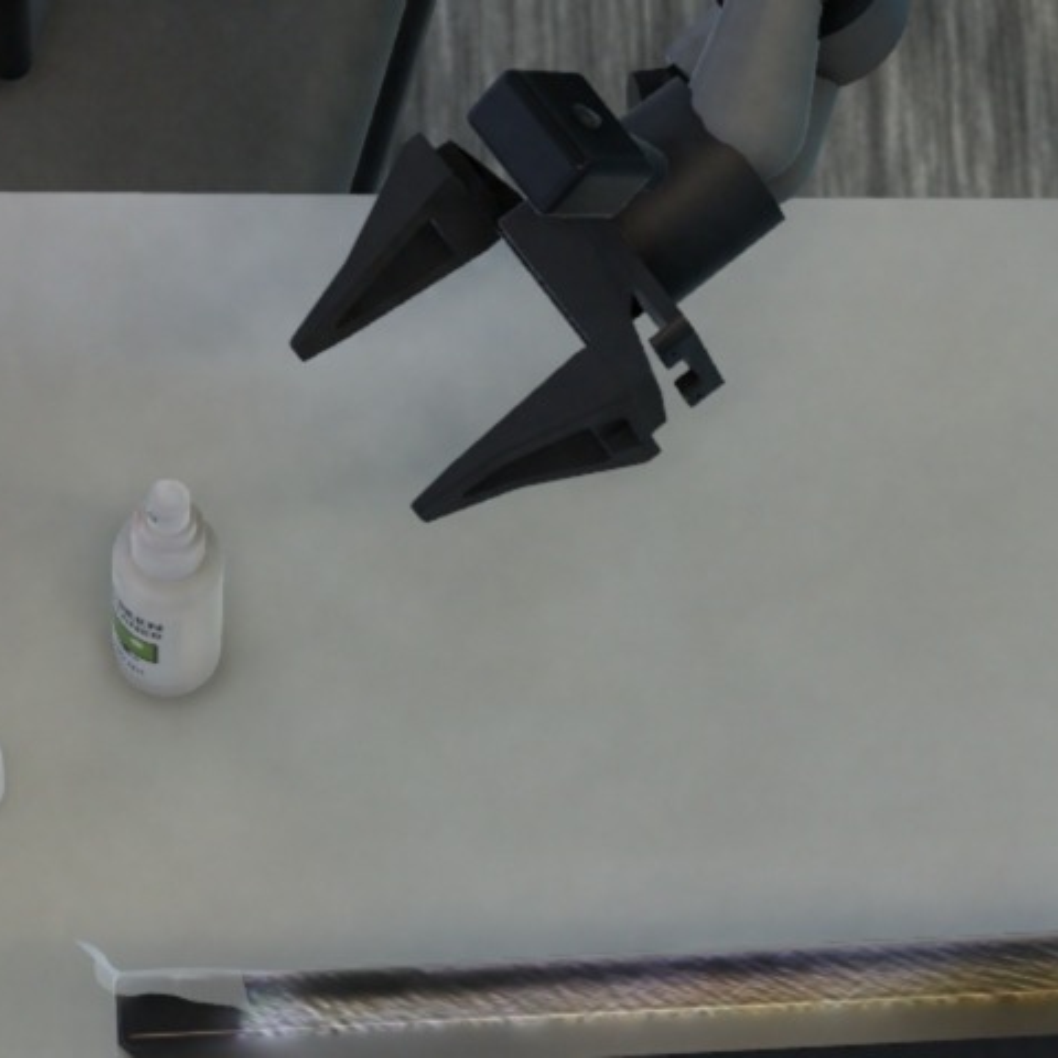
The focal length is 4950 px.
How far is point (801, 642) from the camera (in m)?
1.685
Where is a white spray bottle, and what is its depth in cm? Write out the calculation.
Location: (164, 655)
Opposite edges: (112, 587), (222, 587)
Span in pixels = 222 - 112 = 110 px
Real span ≈ 3.6 cm
Depth = focal length · real span / span in pixels = 4950 · 3.6 / 110 = 162.0 cm
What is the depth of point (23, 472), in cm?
169.5
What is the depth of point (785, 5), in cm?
150.7
